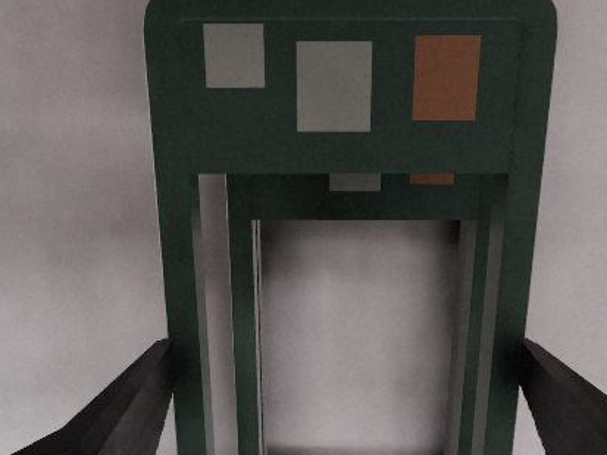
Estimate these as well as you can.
**Question:** Tell me the distance between the camera and point [498, 223]. I need it in m.
**Answer:** 0.085 metres.

**Question:** I'd like the distance from the camera to point [568, 419]. I need it in m.
**Answer:** 0.067 metres.

**Question:** Is point [366, 93] out past 0.05 metres from the camera? Return a boolean.
**Answer:** True

